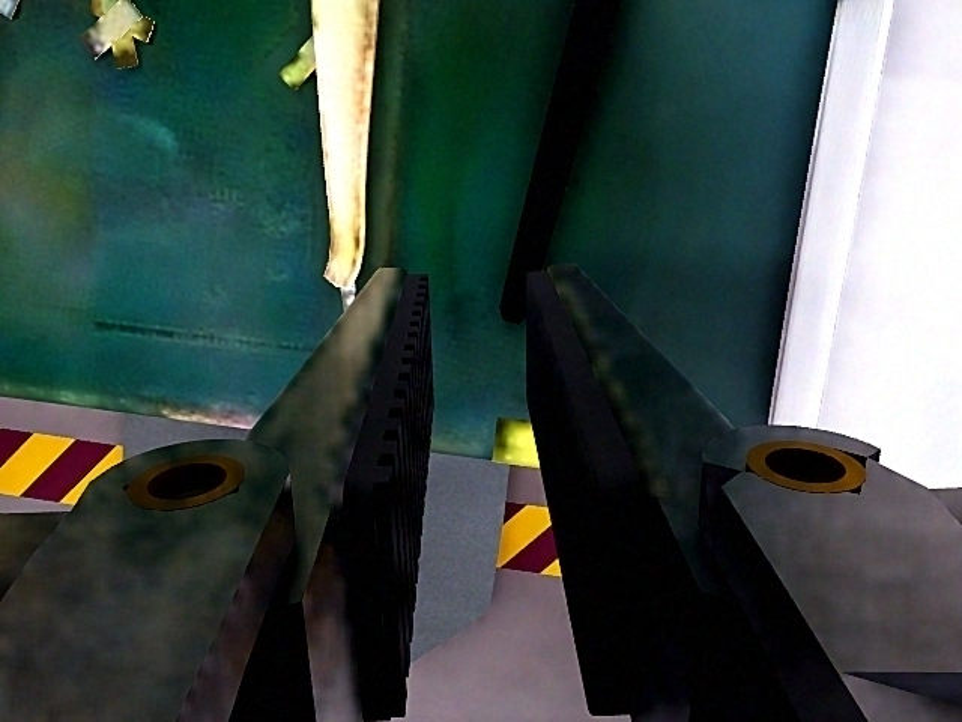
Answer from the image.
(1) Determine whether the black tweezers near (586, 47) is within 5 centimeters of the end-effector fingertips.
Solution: Nope.
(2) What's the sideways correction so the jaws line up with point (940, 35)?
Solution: Right by 4.1 inches.
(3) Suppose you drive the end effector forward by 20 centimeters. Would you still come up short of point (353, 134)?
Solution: Nope.
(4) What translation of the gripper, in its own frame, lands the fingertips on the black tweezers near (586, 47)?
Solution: Right by 1.0 inches, up by 1.7 inches, forward by 3.3 inches.
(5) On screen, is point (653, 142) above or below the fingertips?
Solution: Above.
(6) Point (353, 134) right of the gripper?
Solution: Nope.
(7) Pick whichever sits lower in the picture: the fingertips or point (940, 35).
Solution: The fingertips.
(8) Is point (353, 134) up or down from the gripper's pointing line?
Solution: Up.
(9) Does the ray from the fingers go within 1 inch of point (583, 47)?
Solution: Nope.
